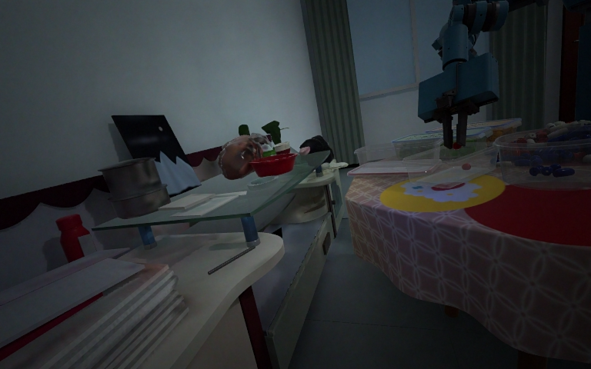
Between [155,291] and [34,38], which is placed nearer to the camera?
[155,291]

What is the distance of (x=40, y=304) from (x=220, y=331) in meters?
0.276

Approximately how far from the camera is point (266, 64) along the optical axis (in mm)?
2029

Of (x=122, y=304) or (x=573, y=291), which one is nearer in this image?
(x=573, y=291)

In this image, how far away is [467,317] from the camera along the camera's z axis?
0.831 meters

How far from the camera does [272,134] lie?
4.583 ft

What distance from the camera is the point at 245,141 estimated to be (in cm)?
93.4

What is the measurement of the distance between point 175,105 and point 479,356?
134.9 centimetres

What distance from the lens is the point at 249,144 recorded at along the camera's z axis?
3.075ft

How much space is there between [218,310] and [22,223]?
0.507m

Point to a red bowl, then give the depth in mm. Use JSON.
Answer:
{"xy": [265, 164], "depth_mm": 844}

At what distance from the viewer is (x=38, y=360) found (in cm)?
28.4

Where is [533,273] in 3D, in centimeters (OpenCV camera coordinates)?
(25.5, 9.5, 27.2)

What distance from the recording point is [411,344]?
30.62 inches

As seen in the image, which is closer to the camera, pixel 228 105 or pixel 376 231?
pixel 376 231

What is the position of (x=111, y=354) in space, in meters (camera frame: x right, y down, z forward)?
(-0.231, 0.215, 0.321)

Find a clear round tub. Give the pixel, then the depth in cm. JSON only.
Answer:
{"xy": [565, 171], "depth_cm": 35.8}

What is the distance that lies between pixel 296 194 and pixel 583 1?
1.130 meters

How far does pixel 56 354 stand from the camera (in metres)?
0.289
